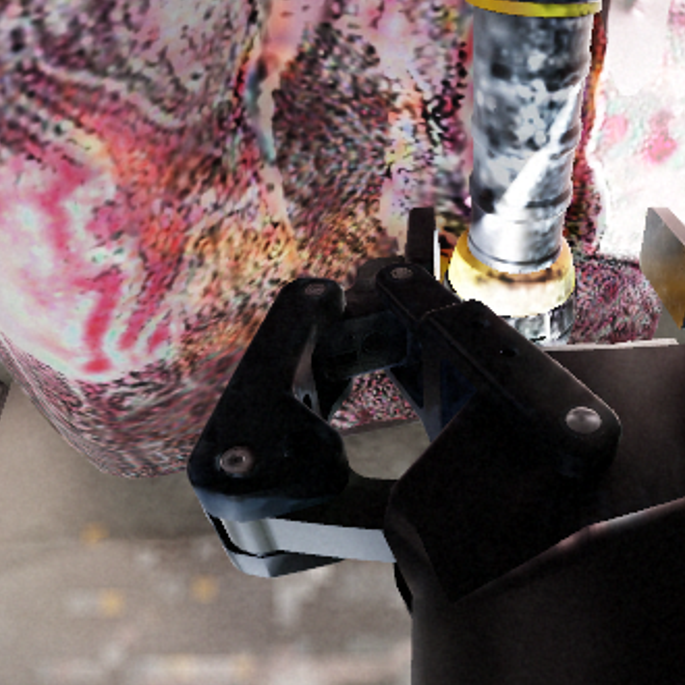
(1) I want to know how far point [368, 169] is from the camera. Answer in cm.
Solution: Roughly 24.0 cm.
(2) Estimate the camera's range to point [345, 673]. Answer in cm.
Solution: About 30.0 cm from the camera.
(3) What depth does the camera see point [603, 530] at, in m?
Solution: Somewhere near 0.044 m.
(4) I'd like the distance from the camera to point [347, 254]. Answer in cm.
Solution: About 28.4 cm.
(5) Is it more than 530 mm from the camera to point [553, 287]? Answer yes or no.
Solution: No
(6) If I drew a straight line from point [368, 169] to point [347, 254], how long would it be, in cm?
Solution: Close to 5.5 cm.
